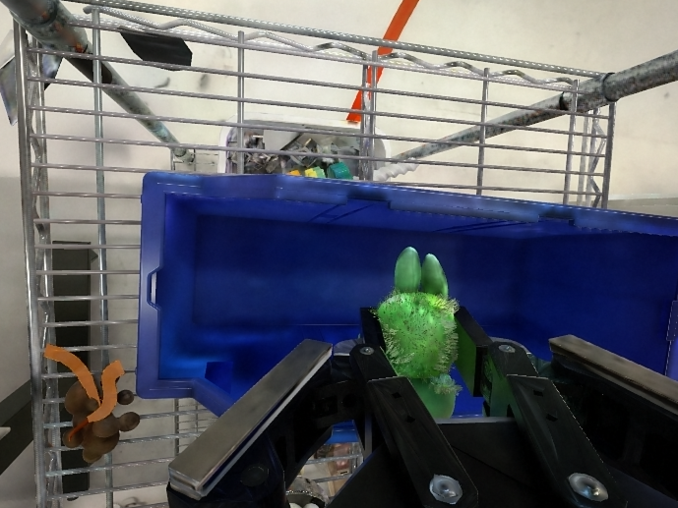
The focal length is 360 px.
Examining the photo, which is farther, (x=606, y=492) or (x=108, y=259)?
(x=108, y=259)

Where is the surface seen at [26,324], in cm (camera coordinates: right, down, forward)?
(-76.8, 17.4, 88.0)

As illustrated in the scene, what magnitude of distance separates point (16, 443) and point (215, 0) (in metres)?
1.044

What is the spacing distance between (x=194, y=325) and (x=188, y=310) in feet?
0.056

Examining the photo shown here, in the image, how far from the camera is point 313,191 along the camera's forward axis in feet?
0.578

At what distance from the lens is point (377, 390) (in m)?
0.095

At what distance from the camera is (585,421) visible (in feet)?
0.381

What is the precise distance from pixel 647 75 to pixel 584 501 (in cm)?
40.7

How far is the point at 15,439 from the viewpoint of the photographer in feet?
2.010

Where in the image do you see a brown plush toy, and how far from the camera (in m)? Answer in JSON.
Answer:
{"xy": [97, 395], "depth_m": 0.264}

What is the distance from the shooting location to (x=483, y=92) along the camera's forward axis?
350 millimetres

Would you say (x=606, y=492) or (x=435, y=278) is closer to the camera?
(x=606, y=492)

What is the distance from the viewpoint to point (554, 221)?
234 millimetres

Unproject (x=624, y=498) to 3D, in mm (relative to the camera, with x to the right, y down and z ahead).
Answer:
(50, 43, 65)

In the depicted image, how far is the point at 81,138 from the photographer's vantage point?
26.4 cm

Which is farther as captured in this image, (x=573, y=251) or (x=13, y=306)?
(x=13, y=306)

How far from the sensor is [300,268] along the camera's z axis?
12.32 inches

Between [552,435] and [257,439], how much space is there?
0.214 ft
